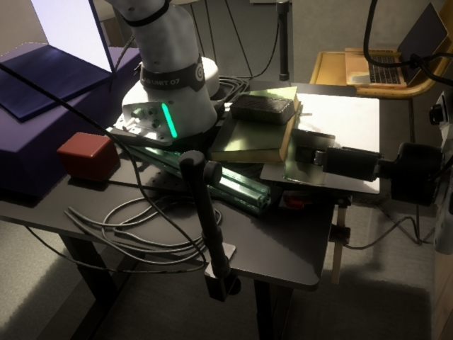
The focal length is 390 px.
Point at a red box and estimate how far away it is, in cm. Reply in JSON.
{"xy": [88, 150], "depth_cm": 77.5}
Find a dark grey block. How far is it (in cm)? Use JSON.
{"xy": [283, 109], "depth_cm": 71.6}
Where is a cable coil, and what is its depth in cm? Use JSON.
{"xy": [115, 245], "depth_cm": 65.3}
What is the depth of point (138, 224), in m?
0.71
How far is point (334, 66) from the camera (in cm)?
154.5
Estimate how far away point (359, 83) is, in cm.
139.6
